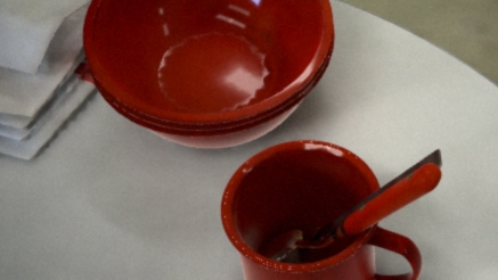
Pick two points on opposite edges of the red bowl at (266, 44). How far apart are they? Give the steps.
True size ≈ 16.2 cm
Edges: (83, 30), (332, 30)
Size in pixels = 332 - 83 = 249 px
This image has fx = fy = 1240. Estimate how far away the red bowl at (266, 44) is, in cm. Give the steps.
Distance = focal length · true size / size in pixels = 1240 · 16.2 / 249 = 80.7 cm
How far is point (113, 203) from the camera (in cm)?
80.6
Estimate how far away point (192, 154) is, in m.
0.830
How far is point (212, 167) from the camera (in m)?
0.822
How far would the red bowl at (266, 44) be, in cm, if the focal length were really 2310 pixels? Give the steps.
Distance = focal length · true size / size in pixels = 2310 · 16.2 / 249 = 150.3 cm
